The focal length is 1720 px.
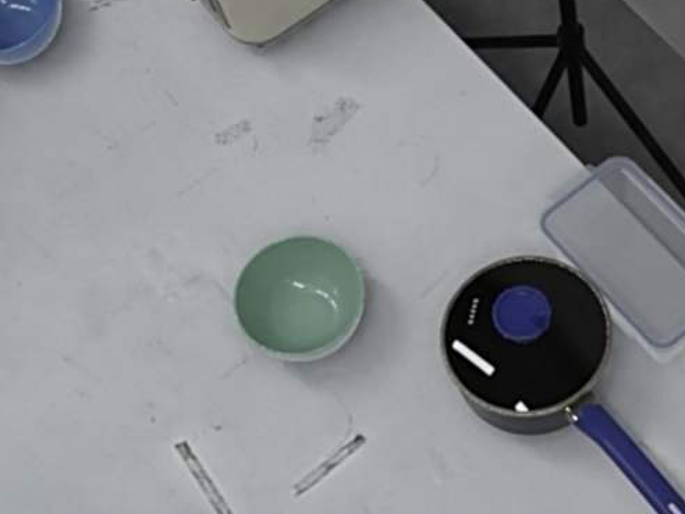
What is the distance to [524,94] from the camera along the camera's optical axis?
2687 millimetres

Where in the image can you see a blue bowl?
(2,14)

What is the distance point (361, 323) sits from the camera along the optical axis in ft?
5.711

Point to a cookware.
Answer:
(560, 341)

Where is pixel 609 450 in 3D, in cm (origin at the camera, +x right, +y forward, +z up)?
(24.0, 154.6, -17.5)

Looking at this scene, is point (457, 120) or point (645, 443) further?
point (457, 120)

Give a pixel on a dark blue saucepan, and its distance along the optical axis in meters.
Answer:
[617, 439], 1.548 meters

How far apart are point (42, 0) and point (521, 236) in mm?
619

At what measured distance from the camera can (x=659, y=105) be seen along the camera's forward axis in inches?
103.82

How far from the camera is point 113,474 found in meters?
1.719

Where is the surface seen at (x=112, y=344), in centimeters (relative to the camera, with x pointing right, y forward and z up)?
(-23.3, 178.0, -8.9)

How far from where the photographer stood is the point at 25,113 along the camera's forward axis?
1.920 metres

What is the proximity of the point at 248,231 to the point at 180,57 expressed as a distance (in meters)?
0.236

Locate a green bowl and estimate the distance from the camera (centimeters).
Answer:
(309, 289), 175.8 centimeters

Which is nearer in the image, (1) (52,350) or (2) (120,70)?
(1) (52,350)

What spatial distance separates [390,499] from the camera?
5.435 ft

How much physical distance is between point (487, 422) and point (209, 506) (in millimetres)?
281

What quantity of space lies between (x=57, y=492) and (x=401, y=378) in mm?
354

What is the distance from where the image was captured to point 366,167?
1816 millimetres

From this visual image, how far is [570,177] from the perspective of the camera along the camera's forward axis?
177.0 cm
